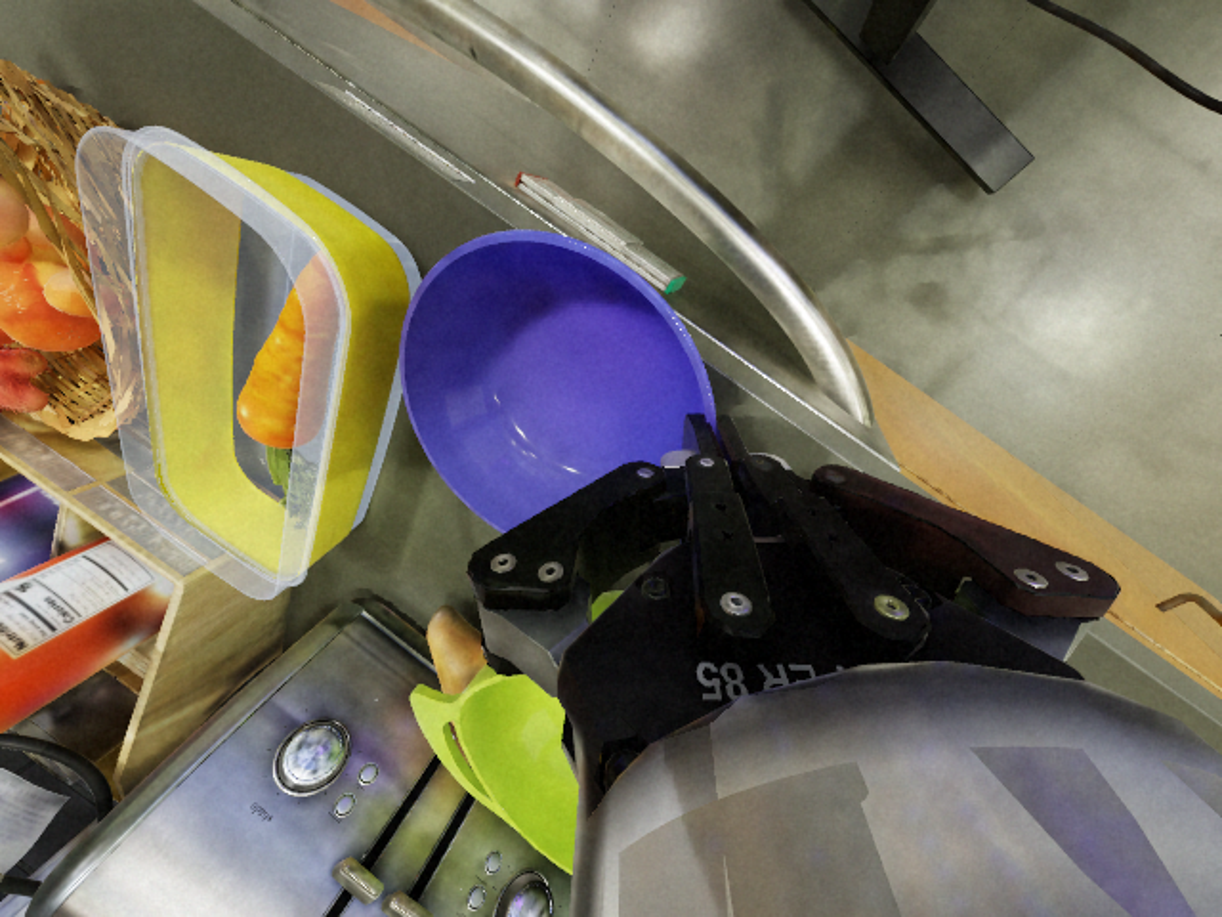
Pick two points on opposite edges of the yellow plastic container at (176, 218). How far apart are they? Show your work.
True size: about 21.6 cm
Edges: (237, 158), (303, 578)
Size in the image = sqrt((303 - 237)^2 + (578 - 158)^2) = 425 px
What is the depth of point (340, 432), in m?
0.221
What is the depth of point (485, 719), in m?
0.250
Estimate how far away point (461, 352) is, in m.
0.213
